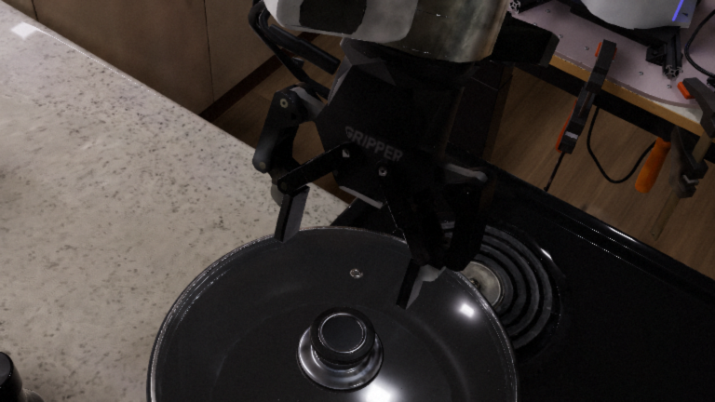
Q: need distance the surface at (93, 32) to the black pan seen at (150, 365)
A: About 111.9 cm apart.
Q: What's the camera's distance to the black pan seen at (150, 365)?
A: It's roughly 57.9 cm from the lens.
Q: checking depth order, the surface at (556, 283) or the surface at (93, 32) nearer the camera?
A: The closer one is the surface at (556, 283).
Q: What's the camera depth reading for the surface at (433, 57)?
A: The depth is 40.5 cm.
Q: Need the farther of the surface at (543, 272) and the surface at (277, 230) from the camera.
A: That's the surface at (543, 272).
